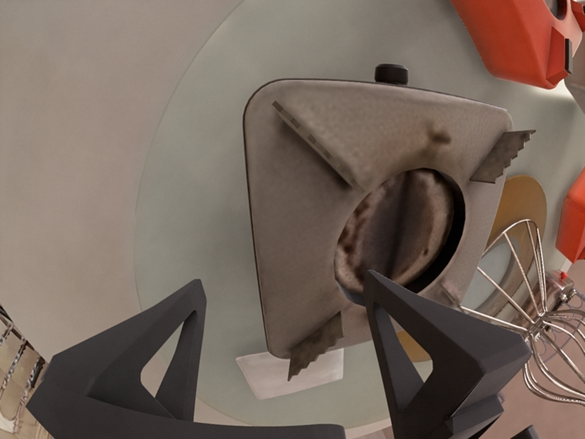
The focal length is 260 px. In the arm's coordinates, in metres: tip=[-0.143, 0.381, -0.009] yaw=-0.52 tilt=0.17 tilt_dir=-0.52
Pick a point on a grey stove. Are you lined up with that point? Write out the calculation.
Grey stove: at (364, 196)
Going straight down, the gripper lands at: (278, 268)
Gap right in the picture: about 0.042 m
Gap up in the picture: about 0.033 m
Picture right, in the arm's axes = (cos(yaw), sin(yaw)) = (cos(-0.52), sin(-0.52)) = (0.868, -0.497)
Picture up, in the arm's axes = (-sin(yaw), cos(yaw)) = (0.497, 0.868)
Move = gap right * picture right + gap up * picture up = 0.042 * (0.868, -0.497) + 0.033 * (0.497, 0.868) = (0.053, 0.008) m
Goal = tip + move = (-0.143, 0.381) + (0.053, 0.008) = (-0.090, 0.389) m
Length of the move = sqrt(0.053^2 + 0.008^2) = 0.054 m
Lined up (within 0.02 m)? 0.054 >= 0.02, so no
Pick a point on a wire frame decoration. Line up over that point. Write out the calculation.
Wire frame decoration: at (531, 327)
Going straight down, the gripper lands at: (278, 268)
Gap right in the picture: about 0.343 m
Gap up in the picture: about -0.176 m
Picture right, in the arm's axes = (cos(yaw), sin(yaw)) = (cos(-0.52), sin(-0.52)) = (0.868, -0.497)
Picture up, in the arm's axes = (-sin(yaw), cos(yaw)) = (0.497, 0.868)
Move = gap right * picture right + gap up * picture up = 0.343 * (0.868, -0.497) + (-0.176) * (0.497, 0.868) = (0.210, -0.323) m
Goal = tip + move = (-0.143, 0.381) + (0.210, -0.323) = (0.067, 0.058) m
Length of the move = sqrt(0.210^2 + (-0.323)^2) = 0.385 m
Lined up before moving (within 0.02 m)? 0.385 >= 0.02, so no
